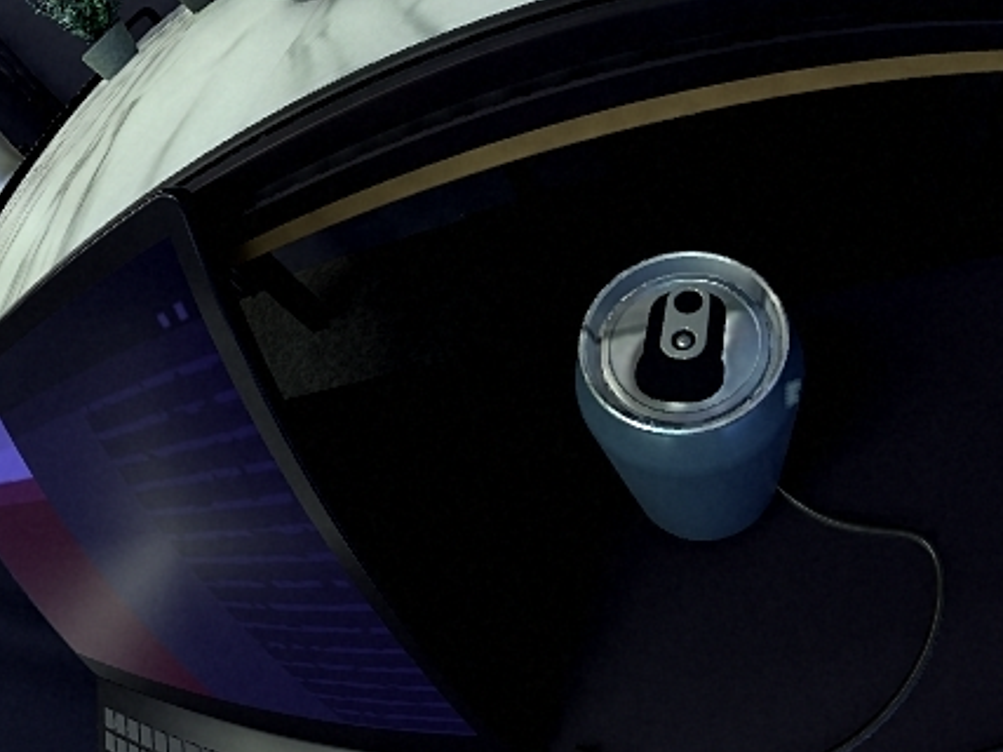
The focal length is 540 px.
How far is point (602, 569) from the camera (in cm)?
22.9
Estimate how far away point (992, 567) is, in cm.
17.4
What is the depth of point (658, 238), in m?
1.04
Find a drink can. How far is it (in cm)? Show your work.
Location: (705, 468)
Edges: (604, 453), (793, 326)
Apparent size = √((793 - 604)² + (453 - 326)²) = 228 px
Physical size ≈ 6.0 cm
Distance from the camera = focal length · physical size / apparent size = 540 · 6.0 / 228 = 14.2 cm
